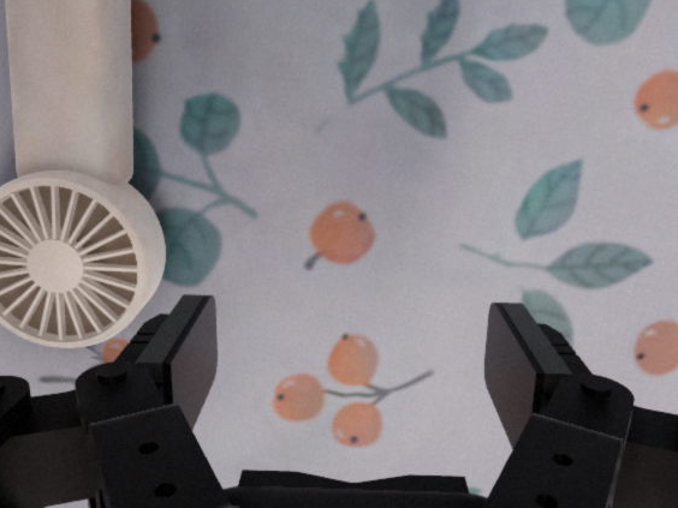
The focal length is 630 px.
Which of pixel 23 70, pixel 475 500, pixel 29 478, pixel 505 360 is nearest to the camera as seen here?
pixel 475 500

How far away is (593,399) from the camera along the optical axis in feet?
0.343

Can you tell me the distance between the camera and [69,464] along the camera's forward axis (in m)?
0.104

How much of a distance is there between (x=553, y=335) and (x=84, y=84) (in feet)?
0.529

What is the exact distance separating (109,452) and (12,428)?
0.029 m

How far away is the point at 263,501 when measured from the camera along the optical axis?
0.081 meters

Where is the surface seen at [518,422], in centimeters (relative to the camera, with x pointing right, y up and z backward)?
(3.6, -3.3, -12.5)

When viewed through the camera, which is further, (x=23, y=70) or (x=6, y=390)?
(x=23, y=70)

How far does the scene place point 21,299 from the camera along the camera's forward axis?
8.44 inches

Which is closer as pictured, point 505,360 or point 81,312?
point 505,360

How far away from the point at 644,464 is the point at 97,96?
183 mm

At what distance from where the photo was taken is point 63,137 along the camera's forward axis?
20.6 centimetres

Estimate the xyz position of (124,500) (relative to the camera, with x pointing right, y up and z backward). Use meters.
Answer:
(-0.024, -0.028, -0.072)

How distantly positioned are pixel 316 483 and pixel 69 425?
0.044 metres

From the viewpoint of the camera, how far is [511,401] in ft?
0.429

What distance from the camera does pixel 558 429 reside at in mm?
87

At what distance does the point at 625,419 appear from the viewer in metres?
0.099
